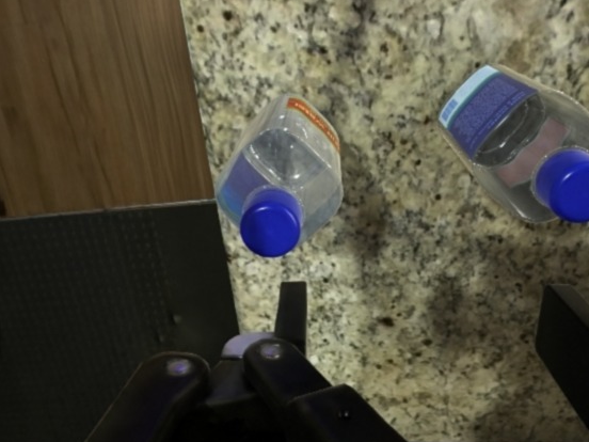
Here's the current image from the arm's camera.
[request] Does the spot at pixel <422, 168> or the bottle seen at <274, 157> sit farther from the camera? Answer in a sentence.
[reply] Of the spot at pixel <422, 168> and the bottle seen at <274, 157>, the camera is farther from the spot at pixel <422, 168>.
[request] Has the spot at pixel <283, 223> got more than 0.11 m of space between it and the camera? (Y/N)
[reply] Y.
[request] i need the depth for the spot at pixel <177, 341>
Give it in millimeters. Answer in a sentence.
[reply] Relative to the camera, the spot at pixel <177, 341> sits at a depth of 1621 mm.
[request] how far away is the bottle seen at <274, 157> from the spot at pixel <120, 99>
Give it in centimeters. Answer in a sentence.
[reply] The vector from the spot at pixel <120, 99> to the bottle seen at <274, 157> has a length of 116.5 cm.
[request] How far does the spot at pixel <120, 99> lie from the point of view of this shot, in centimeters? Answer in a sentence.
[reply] The estimated depth of the spot at pixel <120, 99> from the camera is 136.9 cm.
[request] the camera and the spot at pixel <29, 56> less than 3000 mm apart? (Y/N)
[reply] Y.
